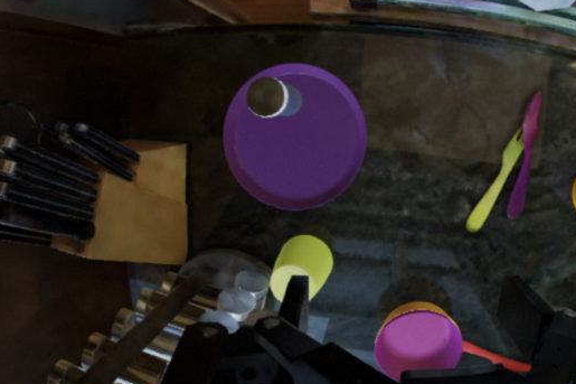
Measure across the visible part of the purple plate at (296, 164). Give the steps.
Real span: about 18.8 cm
Opposite edges: (243, 187), (346, 85)
Span in the image = sqrt((346 - 243)^2 + (187 - 85)^2) = 145 px
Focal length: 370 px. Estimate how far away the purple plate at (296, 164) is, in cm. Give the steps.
Distance = focal length * real span / span in the image = 370 * 18.8 / 145 = 48.0 cm
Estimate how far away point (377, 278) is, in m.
0.506
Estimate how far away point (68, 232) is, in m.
0.283
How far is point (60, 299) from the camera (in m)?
0.401
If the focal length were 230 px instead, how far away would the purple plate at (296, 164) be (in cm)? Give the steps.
Distance = focal length * real span / span in the image = 230 * 18.8 / 145 = 29.8 cm
